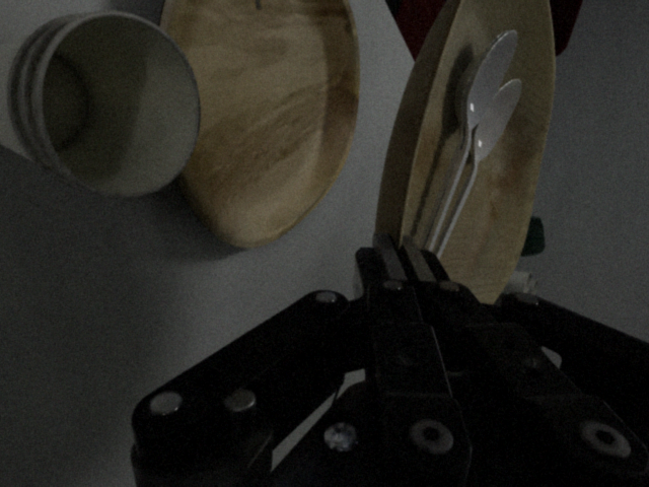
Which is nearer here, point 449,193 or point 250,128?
point 449,193

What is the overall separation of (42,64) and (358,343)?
0.498 ft

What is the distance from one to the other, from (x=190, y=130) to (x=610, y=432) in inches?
8.41

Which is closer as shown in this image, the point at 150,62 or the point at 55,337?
the point at 150,62

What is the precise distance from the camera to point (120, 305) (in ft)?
1.14

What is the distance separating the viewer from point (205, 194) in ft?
1.18

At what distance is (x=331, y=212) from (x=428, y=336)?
47.1 cm

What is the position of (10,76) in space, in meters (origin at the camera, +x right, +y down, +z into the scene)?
(-0.123, -0.065, 0.179)

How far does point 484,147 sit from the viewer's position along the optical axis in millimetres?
292

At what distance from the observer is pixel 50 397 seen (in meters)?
0.32

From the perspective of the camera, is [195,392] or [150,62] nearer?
[195,392]

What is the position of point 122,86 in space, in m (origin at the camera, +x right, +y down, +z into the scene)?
(-0.109, -0.085, 0.248)

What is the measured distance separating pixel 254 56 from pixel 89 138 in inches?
6.85

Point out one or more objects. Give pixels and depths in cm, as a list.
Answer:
- white plastic spoon (487,90): 26.0 cm

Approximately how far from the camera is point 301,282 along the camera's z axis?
1.785ft

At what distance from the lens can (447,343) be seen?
0.11m

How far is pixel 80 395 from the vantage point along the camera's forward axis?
1.103 feet

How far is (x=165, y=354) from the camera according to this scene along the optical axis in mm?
395
